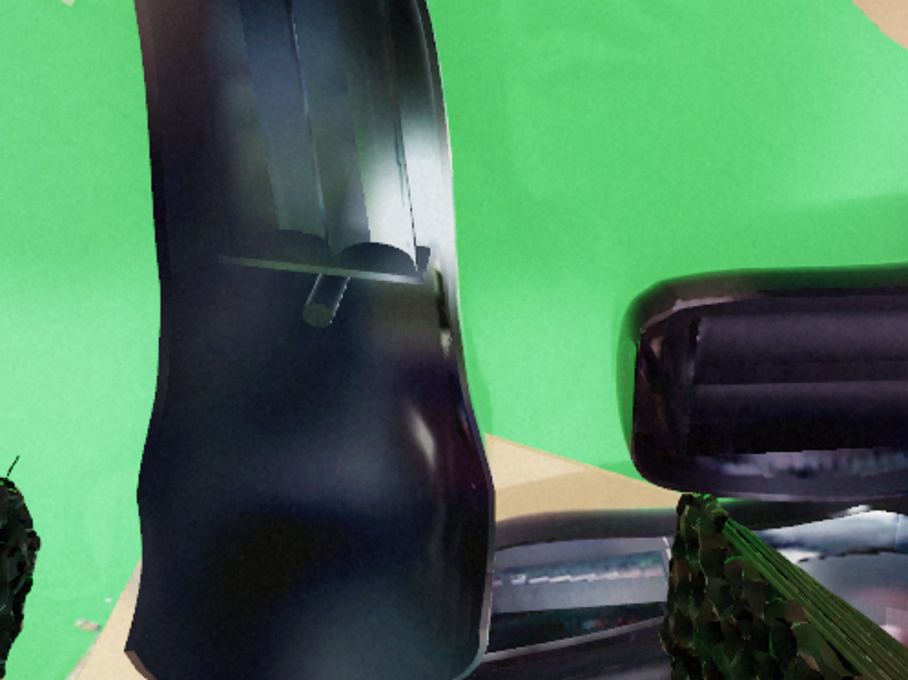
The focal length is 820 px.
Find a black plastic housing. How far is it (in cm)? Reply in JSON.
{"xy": [314, 538], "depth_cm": 17.2}
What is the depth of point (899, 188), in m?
0.158
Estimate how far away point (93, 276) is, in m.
0.159
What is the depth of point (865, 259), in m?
0.166
